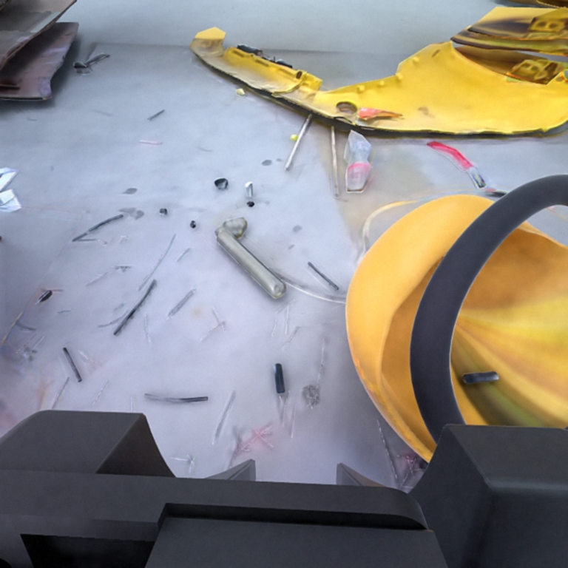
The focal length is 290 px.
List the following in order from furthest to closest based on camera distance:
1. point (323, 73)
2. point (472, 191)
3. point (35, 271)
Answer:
point (323, 73) > point (472, 191) > point (35, 271)

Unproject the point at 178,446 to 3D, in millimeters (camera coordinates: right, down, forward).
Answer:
(-87, 134, 240)

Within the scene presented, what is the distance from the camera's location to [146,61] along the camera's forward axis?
2.451ft

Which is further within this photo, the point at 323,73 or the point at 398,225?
the point at 323,73

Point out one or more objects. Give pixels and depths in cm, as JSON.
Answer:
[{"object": "curved strip", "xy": [475, 171], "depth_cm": 46.4}, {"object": "grey-green metallic rod", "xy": [268, 280], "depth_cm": 31.6}, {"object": "long yellow panel", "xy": [457, 85], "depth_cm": 61.8}]

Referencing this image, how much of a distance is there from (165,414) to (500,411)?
0.915ft

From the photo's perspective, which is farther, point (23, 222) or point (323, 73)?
point (323, 73)

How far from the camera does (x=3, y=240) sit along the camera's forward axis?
1.231 feet

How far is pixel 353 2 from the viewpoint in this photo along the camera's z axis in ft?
3.66

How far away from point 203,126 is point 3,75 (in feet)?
1.43

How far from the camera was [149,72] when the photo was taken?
702 millimetres

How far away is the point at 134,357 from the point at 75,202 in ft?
0.92

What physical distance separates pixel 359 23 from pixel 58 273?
116.0cm

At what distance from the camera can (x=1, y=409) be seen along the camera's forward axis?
0.841 ft

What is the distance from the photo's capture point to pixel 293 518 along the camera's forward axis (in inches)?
1.25

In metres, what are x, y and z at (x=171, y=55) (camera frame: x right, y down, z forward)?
(-0.298, -0.609, 0.773)

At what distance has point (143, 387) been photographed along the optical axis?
0.27 m

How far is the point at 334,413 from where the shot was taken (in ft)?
0.84
